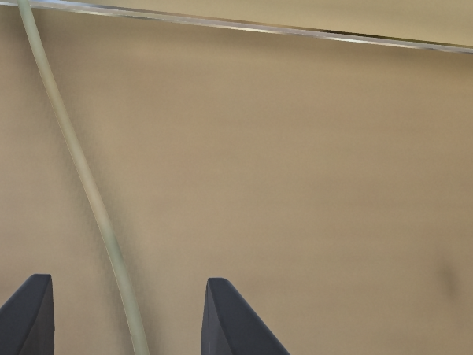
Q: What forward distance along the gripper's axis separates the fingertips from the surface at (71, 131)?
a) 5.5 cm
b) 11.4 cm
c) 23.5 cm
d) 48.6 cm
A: a) 5.5 cm
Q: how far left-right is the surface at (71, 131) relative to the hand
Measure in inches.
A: 0.5 in to the left
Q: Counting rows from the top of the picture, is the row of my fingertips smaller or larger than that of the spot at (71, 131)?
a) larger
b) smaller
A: a) larger
